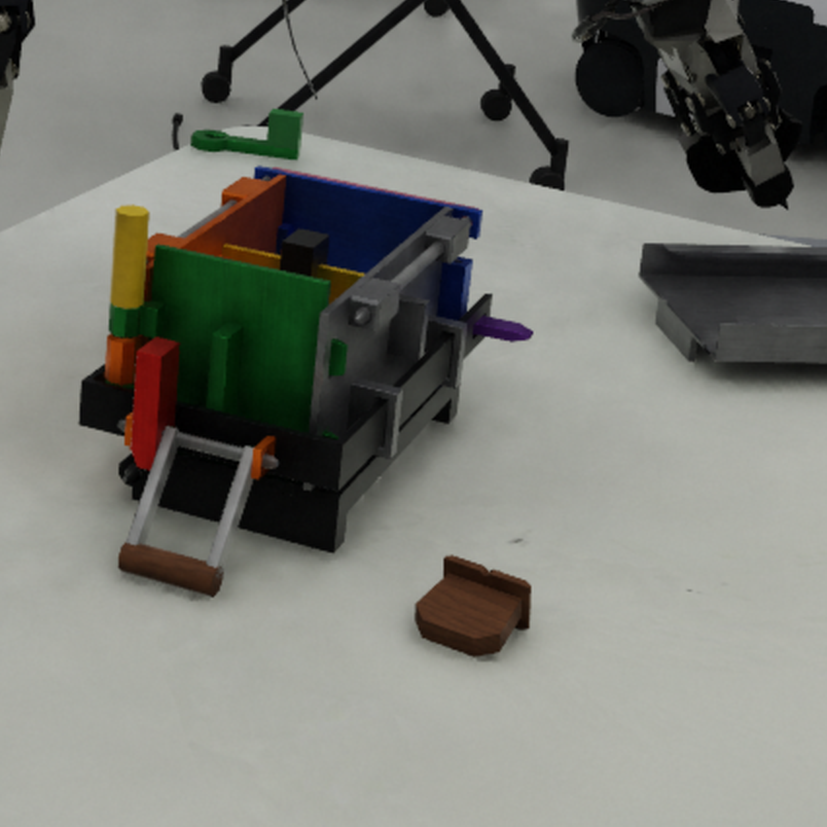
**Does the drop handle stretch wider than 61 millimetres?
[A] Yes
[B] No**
[B]

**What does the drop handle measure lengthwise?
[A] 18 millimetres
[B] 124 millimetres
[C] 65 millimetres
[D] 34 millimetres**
[C]

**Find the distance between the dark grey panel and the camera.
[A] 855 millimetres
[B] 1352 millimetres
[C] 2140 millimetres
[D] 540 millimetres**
[B]

